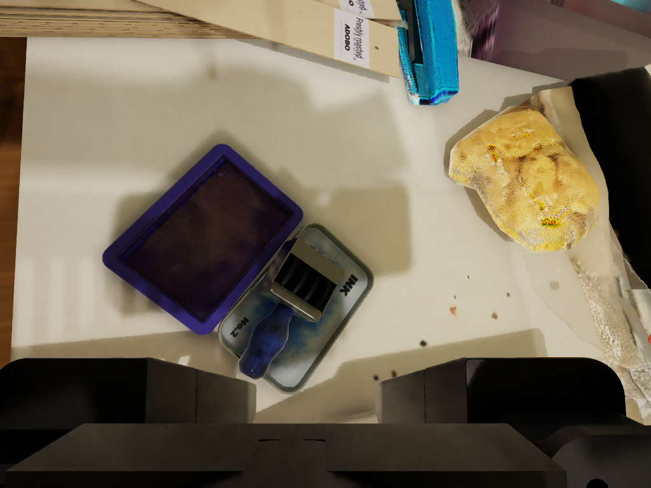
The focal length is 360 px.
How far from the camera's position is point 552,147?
287mm

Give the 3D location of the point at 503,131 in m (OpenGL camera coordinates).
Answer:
(0.143, 0.091, -0.290)

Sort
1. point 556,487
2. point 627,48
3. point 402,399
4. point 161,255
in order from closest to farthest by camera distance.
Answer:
point 556,487 → point 402,399 → point 161,255 → point 627,48

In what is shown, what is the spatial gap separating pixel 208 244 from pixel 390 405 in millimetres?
162

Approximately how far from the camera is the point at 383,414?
116 mm

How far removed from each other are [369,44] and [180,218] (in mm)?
198

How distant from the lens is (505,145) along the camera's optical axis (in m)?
0.287

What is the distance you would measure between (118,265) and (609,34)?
0.462m

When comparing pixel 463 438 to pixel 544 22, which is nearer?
pixel 463 438

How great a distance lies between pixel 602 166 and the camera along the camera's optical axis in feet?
1.023

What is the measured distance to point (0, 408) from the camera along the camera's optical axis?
6.6cm

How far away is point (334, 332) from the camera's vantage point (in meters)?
0.255

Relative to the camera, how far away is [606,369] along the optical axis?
6.6 centimetres

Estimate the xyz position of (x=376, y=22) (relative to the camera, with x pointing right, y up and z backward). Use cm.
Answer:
(4.1, 17.9, -29.2)

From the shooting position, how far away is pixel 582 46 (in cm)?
35.8

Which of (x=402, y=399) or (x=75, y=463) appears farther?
(x=402, y=399)

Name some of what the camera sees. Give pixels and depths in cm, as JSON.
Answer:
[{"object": "stamp", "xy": [314, 278], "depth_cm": 23.0}, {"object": "flat tan strips", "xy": [2, 16], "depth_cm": 20.6}]

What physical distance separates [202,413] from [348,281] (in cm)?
18.5
